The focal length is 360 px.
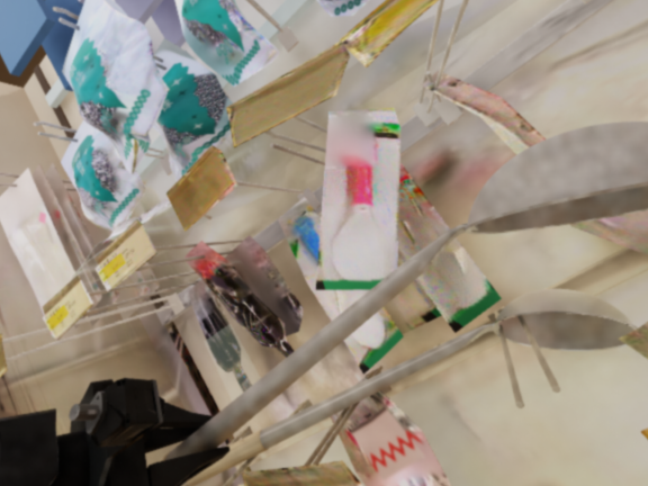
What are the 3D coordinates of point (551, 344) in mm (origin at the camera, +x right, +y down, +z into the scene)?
(262, 113, 434)

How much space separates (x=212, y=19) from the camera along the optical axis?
357 mm

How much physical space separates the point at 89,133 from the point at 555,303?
2.019ft

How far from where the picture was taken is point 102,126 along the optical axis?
14.91 inches

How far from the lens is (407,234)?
18.42 inches

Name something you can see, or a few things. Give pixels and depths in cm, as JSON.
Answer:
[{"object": "white teal packet", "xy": [127, 81], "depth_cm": 34.3}, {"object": "long-handled utensil", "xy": [577, 311], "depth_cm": 33.4}]

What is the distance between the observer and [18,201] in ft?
1.847

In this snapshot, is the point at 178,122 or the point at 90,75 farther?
the point at 178,122

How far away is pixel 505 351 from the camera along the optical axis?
0.337 metres

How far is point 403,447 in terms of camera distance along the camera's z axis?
0.465 meters

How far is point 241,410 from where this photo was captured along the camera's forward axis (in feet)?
0.921

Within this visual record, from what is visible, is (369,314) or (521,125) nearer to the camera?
(369,314)

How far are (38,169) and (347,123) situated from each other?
53.1 centimetres

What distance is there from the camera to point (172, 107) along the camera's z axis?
0.478 metres

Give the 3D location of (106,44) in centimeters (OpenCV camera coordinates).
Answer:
(-22.2, -20.5, 35.2)

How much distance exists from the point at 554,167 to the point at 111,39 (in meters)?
0.409

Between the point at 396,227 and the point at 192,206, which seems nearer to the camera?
the point at 192,206
